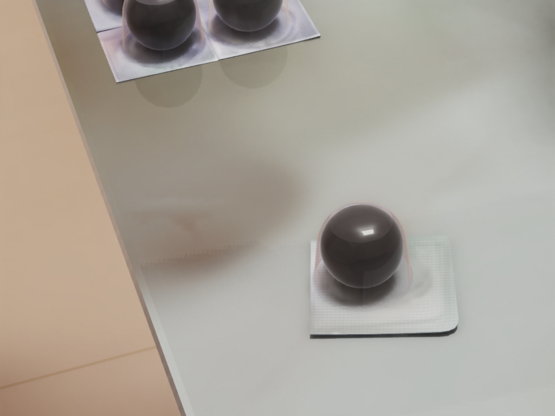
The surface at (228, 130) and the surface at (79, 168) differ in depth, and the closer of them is the surface at (228, 130).
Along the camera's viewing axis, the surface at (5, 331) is 1.083 m out.
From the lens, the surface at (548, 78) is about 0.543 m away.
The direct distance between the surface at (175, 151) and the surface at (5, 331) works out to 0.580 m.
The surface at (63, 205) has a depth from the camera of 1.173 m.
